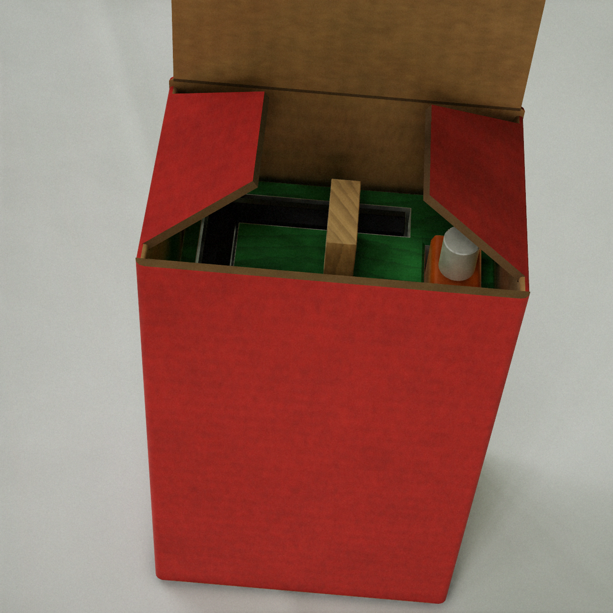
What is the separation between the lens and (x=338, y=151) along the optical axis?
1.327ft

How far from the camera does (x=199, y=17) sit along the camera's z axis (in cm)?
37.1

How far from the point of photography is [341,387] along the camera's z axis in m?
0.382

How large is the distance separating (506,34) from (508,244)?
0.057 meters

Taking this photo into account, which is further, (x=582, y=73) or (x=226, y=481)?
(x=582, y=73)

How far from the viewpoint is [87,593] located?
47.1 cm

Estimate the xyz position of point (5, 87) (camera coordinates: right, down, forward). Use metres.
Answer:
(-0.132, -0.096, 0.622)

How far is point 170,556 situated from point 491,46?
0.648ft

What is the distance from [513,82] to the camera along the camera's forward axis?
14.97 inches

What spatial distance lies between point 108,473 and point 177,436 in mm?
102

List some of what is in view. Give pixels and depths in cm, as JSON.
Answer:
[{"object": "box", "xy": [395, 408], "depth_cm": 38.8}]

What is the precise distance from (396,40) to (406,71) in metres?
0.011

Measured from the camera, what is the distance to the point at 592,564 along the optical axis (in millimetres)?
487

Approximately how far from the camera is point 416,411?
388 mm

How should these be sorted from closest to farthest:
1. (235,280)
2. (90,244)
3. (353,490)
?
(235,280), (353,490), (90,244)

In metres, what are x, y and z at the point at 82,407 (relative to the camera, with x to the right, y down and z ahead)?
(-0.082, 0.037, 0.517)

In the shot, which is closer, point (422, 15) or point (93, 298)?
point (422, 15)

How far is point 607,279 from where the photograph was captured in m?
0.570
